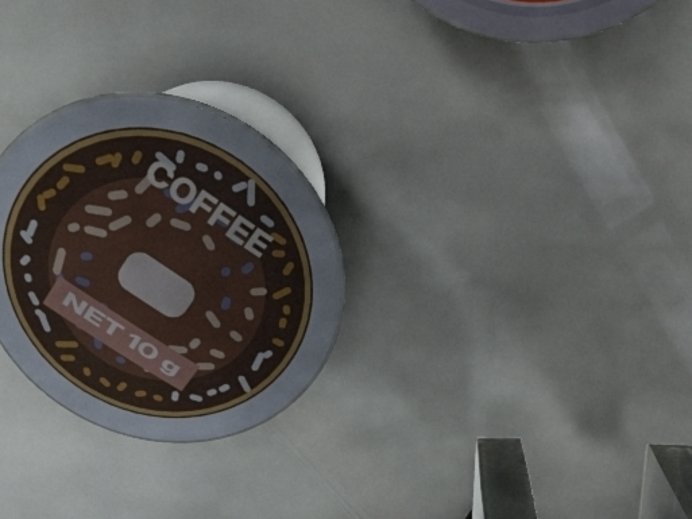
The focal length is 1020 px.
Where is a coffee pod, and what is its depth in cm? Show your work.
Location: (213, 254)
Edge pixels: (128, 91), (187, 443)
Size in the image = √((187 − 128)² + (443 − 91)²) = 357 px
True size ≈ 5.0 cm
Distance from the camera = focal length × true size / size in the image = 1020 × 5.0 / 357 = 14.3 cm
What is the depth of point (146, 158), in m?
0.129
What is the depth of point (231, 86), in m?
0.165
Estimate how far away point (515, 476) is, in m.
0.154
